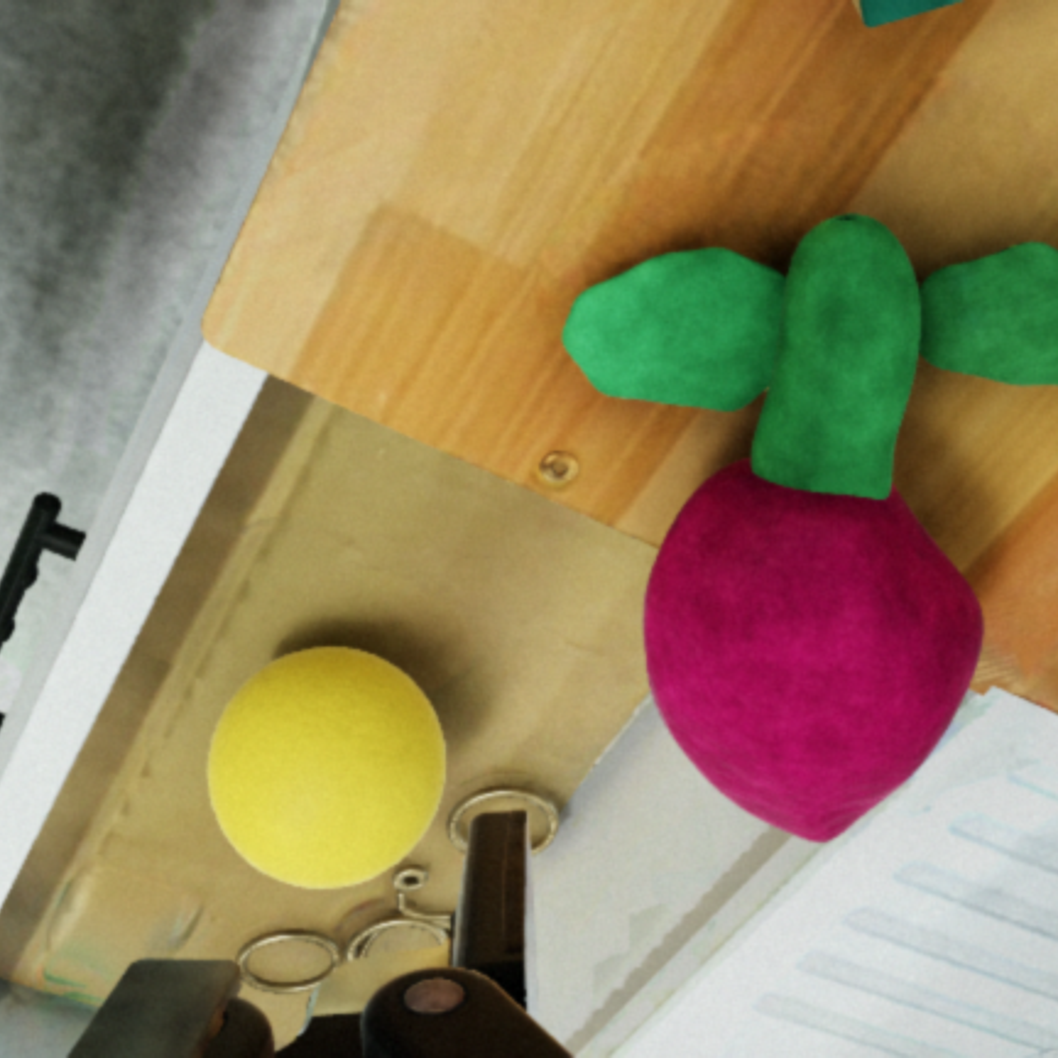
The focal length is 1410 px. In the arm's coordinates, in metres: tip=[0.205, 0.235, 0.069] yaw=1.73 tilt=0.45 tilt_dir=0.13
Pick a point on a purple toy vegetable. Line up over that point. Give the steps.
Purple toy vegetable: at (753, 608)
Spot straight below the gripper: (766, 589)
Offset right in the picture ≈ -0.003 m
Offset up in the picture ≈ -0.004 m
Picture right, in the arm's axes = (cos(yaw), sin(yaw)) = (cos(1.73), sin(1.73)) = (-0.159, 0.987)
Picture up, in the arm's axes = (-sin(yaw), cos(yaw)) = (-0.987, -0.159)
Move = offset right × picture right + offset up × picture up = -0.003 × (-0.159, 0.987) + (-0.004) × (-0.987, -0.159) = (0.004, -0.002) m
New position = tip + move = (0.205, 0.235) + (0.004, -0.002) = (0.209, 0.233) m
Distance to move = √(0.004² + (-0.002)²) = 0.004 m
Lined up already (within 0.02 m)? 0.004 < 0.02, so yes
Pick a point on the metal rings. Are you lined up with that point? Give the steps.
Metal rings: at (417, 919)
Spot straight below the gripper: (766, 589)
Offset right in the picture ≈ -0.083 m
Offset up in the picture ≈ -0.248 m
Picture right, in the arm's axes = (cos(yaw), sin(yaw)) = (cos(1.73), sin(1.73)) = (-0.159, 0.987)
Picture up, in the arm's axes = (-sin(yaw), cos(yaw)) = (-0.987, -0.159)
Move = offset right × picture right + offset up × picture up = -0.083 × (-0.159, 0.987) + (-0.248) × (-0.987, -0.159) = (0.258, -0.042) m
New position = tip + move = (0.205, 0.235) + (0.258, -0.042) = (0.463, 0.193) m
Distance to move = √(0.258² + (-0.042)²) = 0.261 m
Lined up (within 0.02 m)? 0.261 ≥ 0.02, so no
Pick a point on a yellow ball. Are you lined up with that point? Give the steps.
Yellow ball: at (317, 718)
Spot straight below the gripper: (766, 589)
Offset right in the picture ≈ -0.093 m
Offset up in the picture ≈ -0.115 m
Picture right, in the arm's axes = (cos(yaw), sin(yaw)) = (cos(1.73), sin(1.73)) = (-0.159, 0.987)
Picture up, in the arm's axes = (-sin(yaw), cos(yaw)) = (-0.987, -0.159)
Move = offset right × picture right + offset up × picture up = -0.093 × (-0.159, 0.987) + (-0.115) × (-0.987, -0.159) = (0.128, -0.074) m
New position = tip + move = (0.205, 0.235) + (0.128, -0.074) = (0.333, 0.161) m
Distance to move = √(0.128² + (-0.074)²) = 0.148 m
Lined up (within 0.02 m)? 0.148 ≥ 0.02, so no
